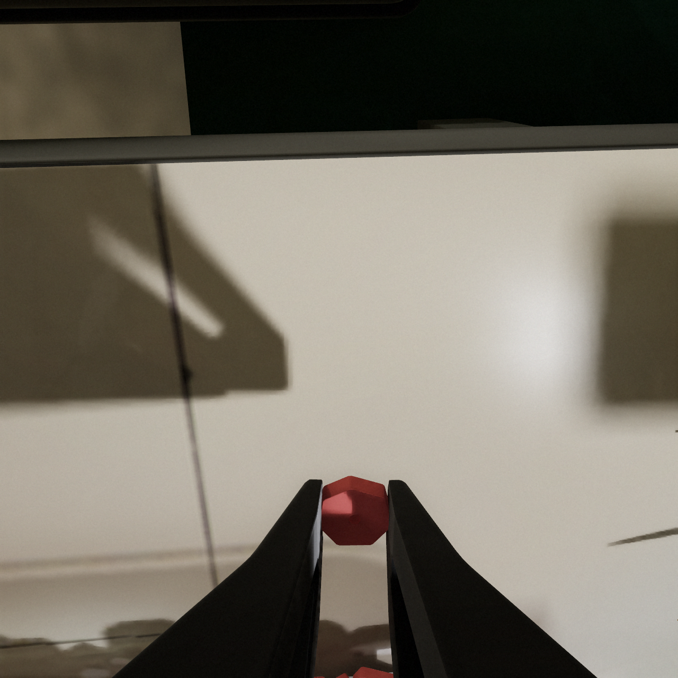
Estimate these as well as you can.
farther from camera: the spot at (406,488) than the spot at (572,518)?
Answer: No.
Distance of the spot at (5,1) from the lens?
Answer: 0.533 m.
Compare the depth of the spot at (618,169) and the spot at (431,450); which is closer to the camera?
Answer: The spot at (618,169).
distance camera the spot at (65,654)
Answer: 0.170 m.
